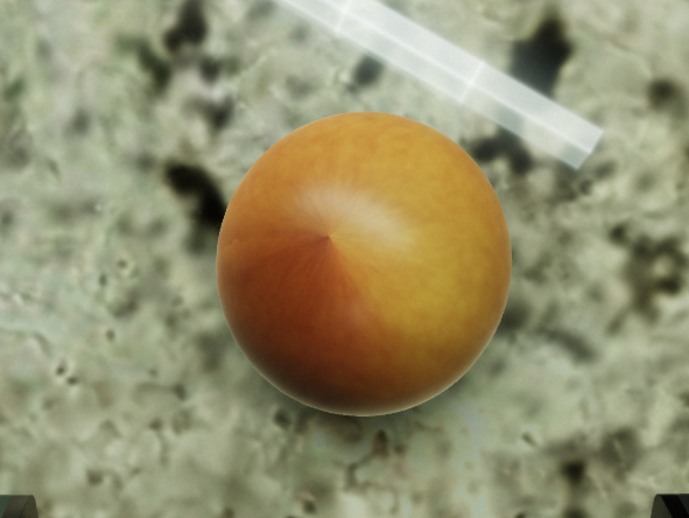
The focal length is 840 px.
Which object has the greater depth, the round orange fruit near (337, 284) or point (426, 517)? point (426, 517)
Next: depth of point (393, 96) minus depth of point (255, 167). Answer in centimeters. 3.7
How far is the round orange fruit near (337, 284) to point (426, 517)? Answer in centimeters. 7.8
